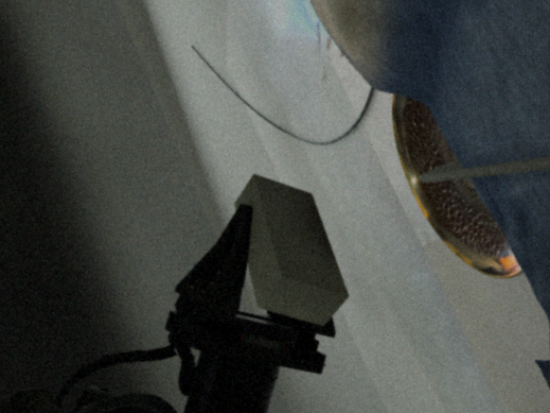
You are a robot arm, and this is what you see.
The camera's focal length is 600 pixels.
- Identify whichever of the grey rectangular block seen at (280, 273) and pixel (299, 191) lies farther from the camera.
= pixel (299, 191)
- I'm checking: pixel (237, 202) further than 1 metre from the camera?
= nope
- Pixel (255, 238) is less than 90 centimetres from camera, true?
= yep
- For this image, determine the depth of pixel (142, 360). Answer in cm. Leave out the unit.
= 51.7
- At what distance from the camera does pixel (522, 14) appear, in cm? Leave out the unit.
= 25.8
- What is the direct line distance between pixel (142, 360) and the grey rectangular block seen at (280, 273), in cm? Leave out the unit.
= 21.7
